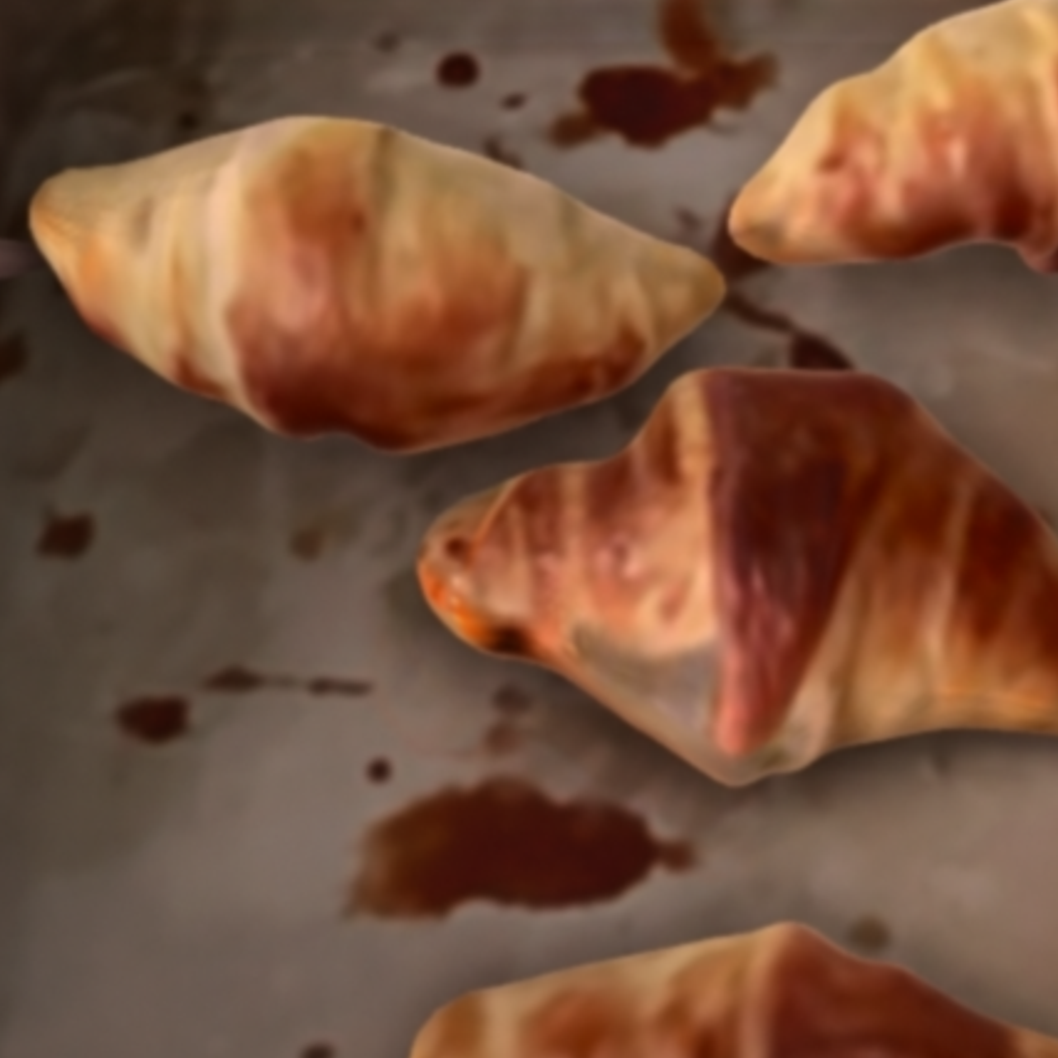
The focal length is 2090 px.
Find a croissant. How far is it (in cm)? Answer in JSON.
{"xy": [437, 253], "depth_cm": 25.5}
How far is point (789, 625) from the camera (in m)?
0.241
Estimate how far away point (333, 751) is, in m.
0.274
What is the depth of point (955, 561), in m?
0.250
